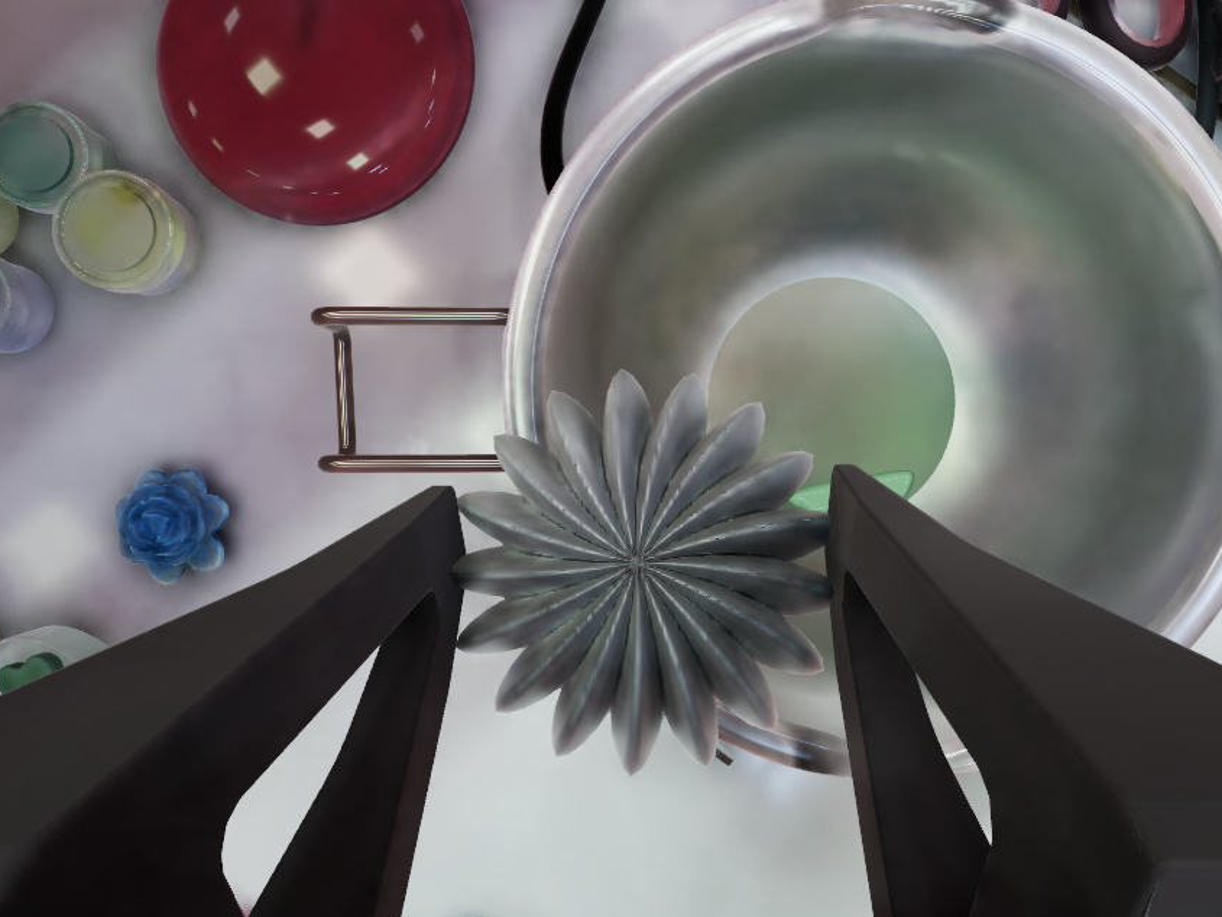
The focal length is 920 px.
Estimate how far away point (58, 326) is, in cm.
29.2
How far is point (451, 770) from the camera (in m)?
0.300
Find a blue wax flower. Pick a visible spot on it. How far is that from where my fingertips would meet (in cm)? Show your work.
Where the fingertips would meet: pixel (643, 514), depth ≈ 12.3 cm
Blue wax flower: pixel (161, 504), depth ≈ 28.3 cm
Ahead = object depth - fingertip depth = 28.3 - 12.3 = 16.0 cm
Right of the fingertips ≈ -15.6 cm
Down from the fingertips ≈ 0.6 cm
Distance = sqrt(ahead^2 + right^2 + down^2) = sqrt(16.0^2 + (-15.6)^2 + 0.6^2) = 22.4 cm
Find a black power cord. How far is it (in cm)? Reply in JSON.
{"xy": [567, 58], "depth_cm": 27.3}
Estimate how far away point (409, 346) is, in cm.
29.6
